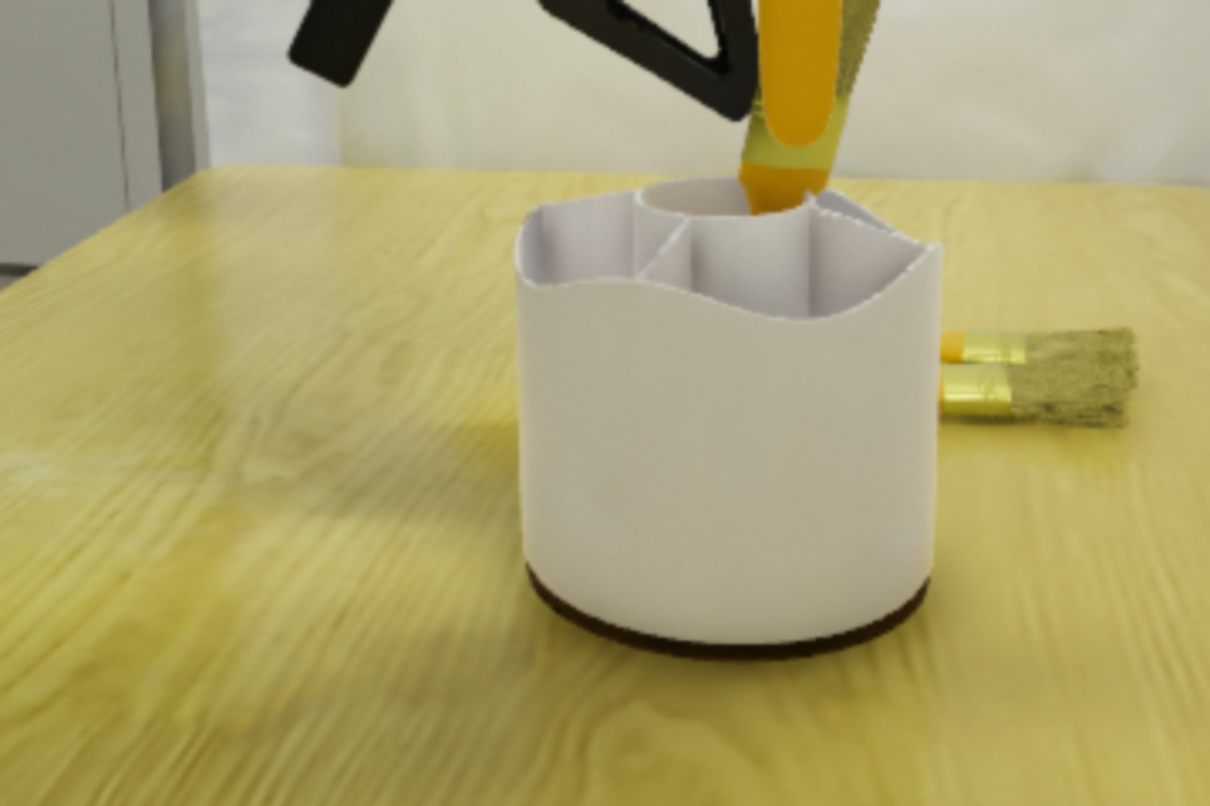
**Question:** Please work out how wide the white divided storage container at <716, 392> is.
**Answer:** 117 mm.

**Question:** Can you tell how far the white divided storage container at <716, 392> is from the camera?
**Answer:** 442 mm.

